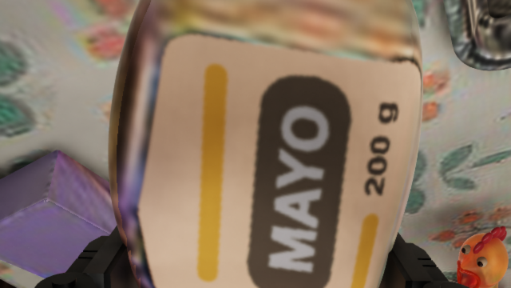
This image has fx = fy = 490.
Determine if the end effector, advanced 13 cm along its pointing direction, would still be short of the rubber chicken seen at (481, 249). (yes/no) Yes
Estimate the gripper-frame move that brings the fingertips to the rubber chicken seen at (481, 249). Right: 16.9 cm, down: 9.0 cm, forward: 20.0 cm
